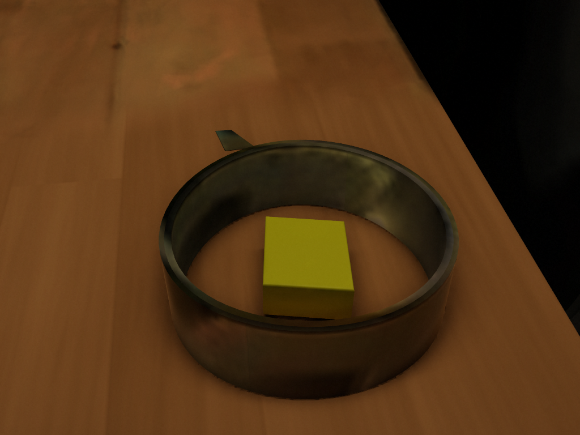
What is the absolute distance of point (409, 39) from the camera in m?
1.019

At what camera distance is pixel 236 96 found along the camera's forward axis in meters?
0.287

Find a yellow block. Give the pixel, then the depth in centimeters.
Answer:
(291,268), 18.9 centimeters

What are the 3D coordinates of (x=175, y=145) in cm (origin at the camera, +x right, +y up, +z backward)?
(-4.7, 2.9, -25.9)

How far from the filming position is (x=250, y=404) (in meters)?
0.172

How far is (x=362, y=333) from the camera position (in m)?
0.160

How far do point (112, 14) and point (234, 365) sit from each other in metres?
0.245

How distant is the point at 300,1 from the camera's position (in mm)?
361

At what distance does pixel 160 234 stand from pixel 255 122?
0.335 ft

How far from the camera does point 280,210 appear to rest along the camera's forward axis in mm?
230

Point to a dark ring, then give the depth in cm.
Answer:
(341, 167), 22.0 cm

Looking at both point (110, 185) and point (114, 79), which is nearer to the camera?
point (110, 185)

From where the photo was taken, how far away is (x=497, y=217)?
22.9 cm

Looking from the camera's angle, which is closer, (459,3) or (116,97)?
(116,97)

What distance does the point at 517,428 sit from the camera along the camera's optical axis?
16.8 centimetres

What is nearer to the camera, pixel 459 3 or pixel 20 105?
pixel 20 105

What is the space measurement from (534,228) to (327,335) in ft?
1.689

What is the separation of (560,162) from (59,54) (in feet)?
1.393

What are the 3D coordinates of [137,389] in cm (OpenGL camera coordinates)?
(-4.2, -4.7, -17.5)
